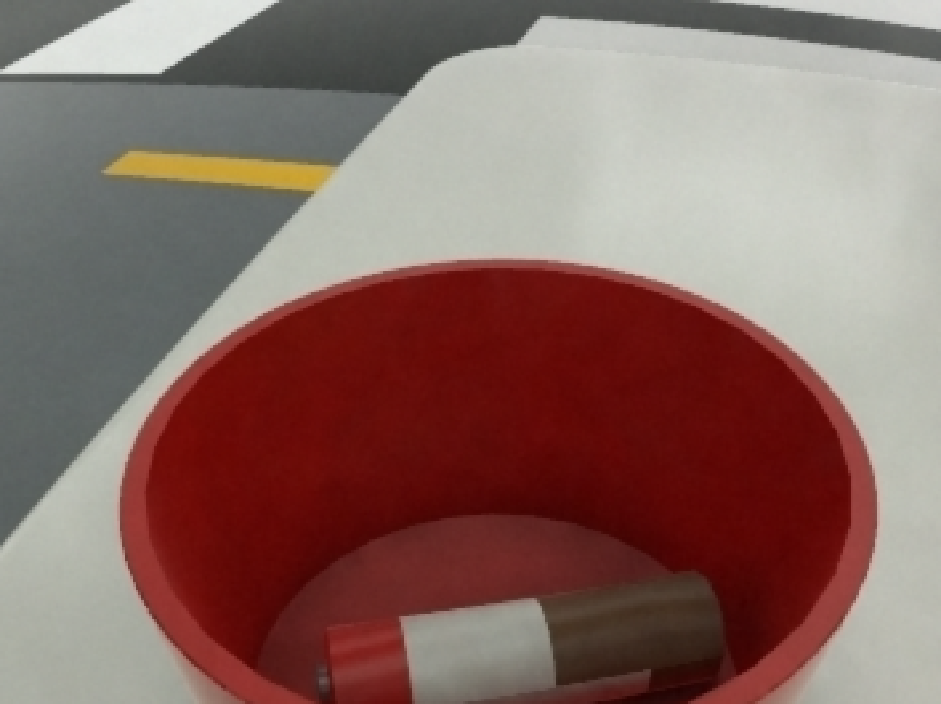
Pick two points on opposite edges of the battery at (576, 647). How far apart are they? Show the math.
Real size ≈ 5.0 cm
Opposite edges: (317, 688), (723, 625)
Size in pixels = √((723 − 317)² + (688 − 625)²) = 411 px
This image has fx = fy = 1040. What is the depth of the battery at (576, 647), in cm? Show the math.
Distance from the camera = focal length × real size / size in pixels = 1040 × 5.0 / 411 = 12.7 cm
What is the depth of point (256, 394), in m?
0.13
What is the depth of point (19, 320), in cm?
158.3
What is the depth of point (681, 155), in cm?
26.9
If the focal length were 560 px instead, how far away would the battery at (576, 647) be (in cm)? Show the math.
Distance from the camera = focal length × real size / size in pixels = 560 × 5.0 / 411 = 6.8 cm
